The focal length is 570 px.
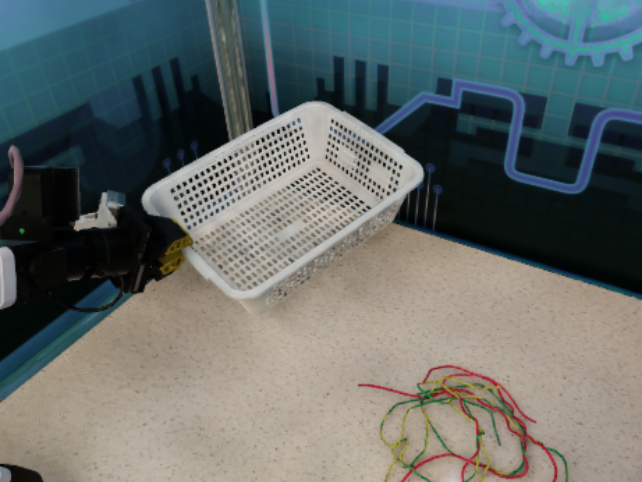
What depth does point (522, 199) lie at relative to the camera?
3.108 ft

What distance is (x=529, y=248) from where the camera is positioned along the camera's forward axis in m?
0.991

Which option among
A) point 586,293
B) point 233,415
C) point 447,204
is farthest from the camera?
point 447,204

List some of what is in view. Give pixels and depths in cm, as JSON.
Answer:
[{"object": "white basket", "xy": [158, 194], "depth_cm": 83.8}]

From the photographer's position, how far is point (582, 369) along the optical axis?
795 mm

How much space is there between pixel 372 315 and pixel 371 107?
37.2 cm

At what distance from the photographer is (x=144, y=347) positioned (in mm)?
875

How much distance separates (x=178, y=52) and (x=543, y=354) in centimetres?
78.3

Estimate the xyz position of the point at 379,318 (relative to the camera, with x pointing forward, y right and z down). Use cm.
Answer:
(89.7, 9.3, 12.3)

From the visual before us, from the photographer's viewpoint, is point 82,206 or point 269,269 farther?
point 82,206

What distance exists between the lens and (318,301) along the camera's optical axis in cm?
93.4

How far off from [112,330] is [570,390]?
0.689 m

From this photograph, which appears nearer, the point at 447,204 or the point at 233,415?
the point at 233,415

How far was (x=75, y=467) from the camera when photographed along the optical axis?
2.367 ft

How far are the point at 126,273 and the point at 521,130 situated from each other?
619 mm

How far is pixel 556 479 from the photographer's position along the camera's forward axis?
0.669 meters

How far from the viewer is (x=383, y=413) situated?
0.758 metres

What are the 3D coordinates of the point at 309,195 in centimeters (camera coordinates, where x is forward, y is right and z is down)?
(95.0, -1.8, -7.5)
